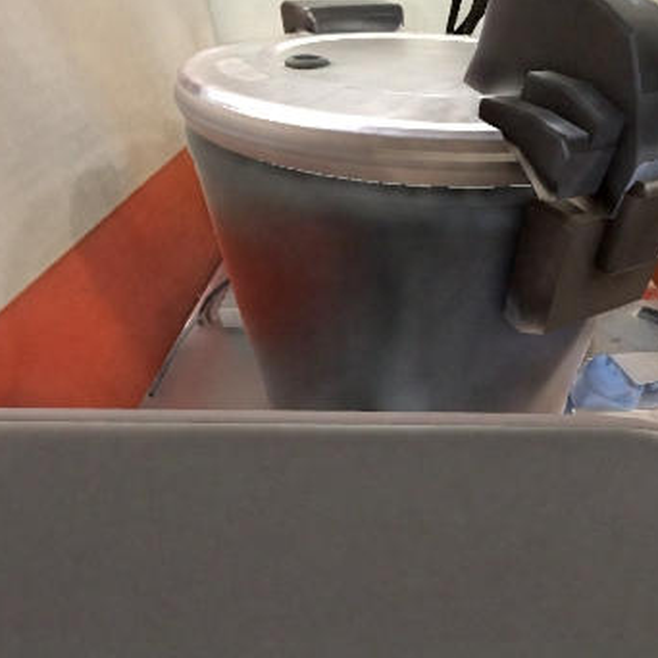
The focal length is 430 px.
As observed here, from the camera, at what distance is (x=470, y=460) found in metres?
0.057

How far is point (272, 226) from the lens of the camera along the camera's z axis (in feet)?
1.003

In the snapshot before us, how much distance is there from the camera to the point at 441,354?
0.993 ft

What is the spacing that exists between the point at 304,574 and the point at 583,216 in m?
0.236

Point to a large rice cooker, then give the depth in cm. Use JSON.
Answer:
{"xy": [430, 191], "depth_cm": 25.1}

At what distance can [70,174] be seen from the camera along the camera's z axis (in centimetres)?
57.2

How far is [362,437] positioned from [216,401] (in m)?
0.568

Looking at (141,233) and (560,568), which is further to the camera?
(141,233)

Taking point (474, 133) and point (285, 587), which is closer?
point (285, 587)

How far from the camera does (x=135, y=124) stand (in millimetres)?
705

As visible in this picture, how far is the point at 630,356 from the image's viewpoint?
48.1 centimetres

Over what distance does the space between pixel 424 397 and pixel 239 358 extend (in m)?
0.399

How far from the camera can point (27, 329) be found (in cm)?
48.2

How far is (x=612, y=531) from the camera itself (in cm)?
4.3

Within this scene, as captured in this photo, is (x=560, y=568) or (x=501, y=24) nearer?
(x=560, y=568)

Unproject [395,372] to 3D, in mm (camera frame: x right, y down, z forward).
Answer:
(56, 38, 320)

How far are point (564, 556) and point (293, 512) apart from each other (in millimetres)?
34

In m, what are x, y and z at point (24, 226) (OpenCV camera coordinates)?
(-0.260, -0.075, 0.501)
